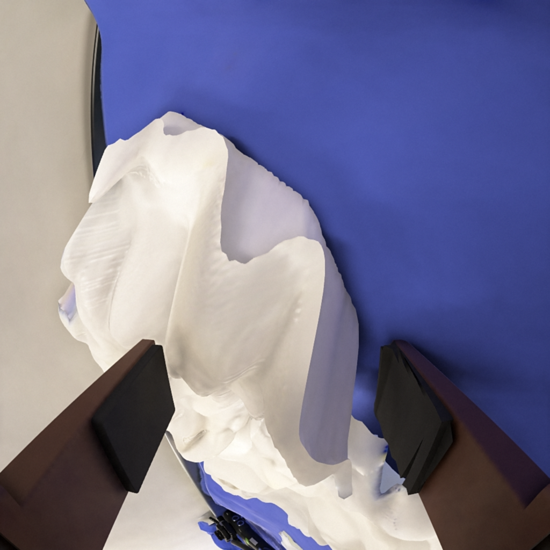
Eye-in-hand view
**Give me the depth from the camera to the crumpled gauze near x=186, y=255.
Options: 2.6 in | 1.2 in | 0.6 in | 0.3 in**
2.6 in

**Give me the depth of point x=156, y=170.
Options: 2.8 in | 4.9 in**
2.8 in

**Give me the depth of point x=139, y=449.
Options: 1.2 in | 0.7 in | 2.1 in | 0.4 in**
2.1 in

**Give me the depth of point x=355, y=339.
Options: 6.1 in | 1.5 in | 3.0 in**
3.0 in

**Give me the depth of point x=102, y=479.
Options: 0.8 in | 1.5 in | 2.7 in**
1.5 in

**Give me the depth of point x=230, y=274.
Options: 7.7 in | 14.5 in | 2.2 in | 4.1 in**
2.2 in

